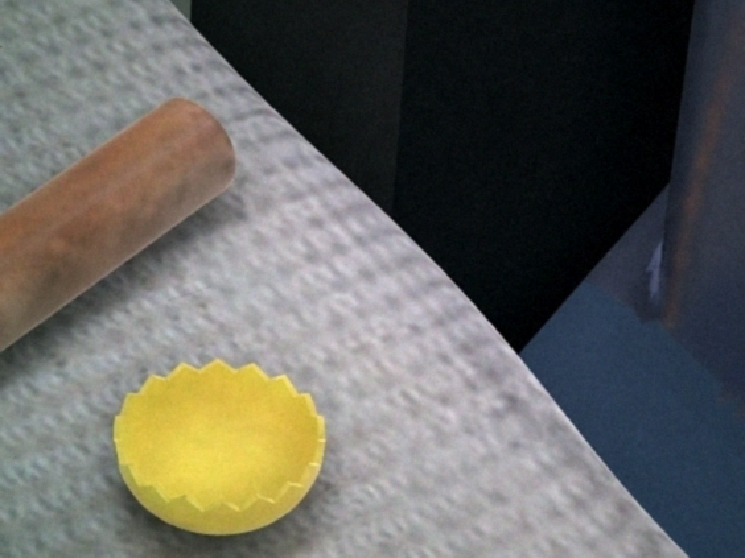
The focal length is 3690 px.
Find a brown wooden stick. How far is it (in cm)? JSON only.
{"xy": [123, 198], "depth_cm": 87.1}
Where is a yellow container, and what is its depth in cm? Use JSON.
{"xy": [194, 457], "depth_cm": 83.5}
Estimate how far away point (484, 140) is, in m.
1.128
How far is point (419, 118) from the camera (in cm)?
110.7
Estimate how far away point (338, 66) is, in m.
1.132
